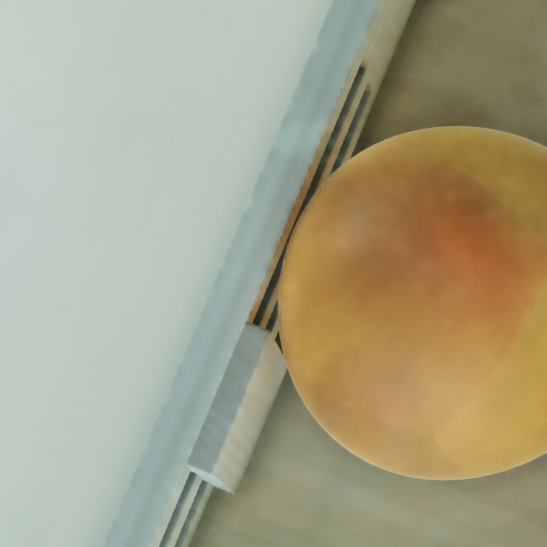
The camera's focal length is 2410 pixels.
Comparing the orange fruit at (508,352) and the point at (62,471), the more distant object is the point at (62,471).
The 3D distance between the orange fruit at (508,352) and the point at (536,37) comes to one hundred four millimetres.
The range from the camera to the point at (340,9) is four hundred eighty-six millimetres.
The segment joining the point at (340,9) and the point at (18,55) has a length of ninety-five millimetres.
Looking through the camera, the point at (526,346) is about four hundred fifty-five millimetres away.
